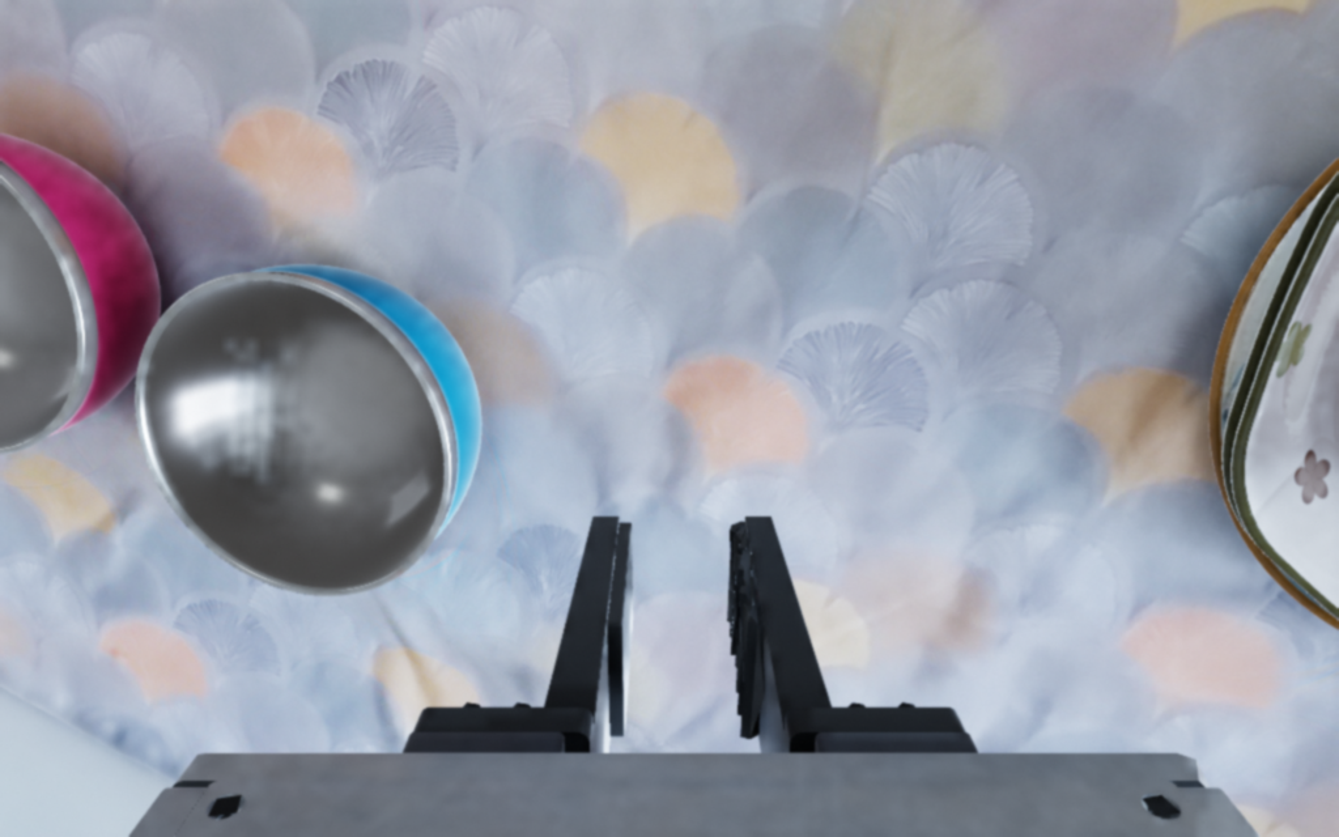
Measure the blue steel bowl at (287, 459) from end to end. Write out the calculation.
Actual span: about 12.8 cm
Opposite edges: (137, 430), (480, 430)
Apparent span = 480 - 137 = 343 px
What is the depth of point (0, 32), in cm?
35.4
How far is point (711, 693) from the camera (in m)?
0.391
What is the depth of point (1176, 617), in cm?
34.0
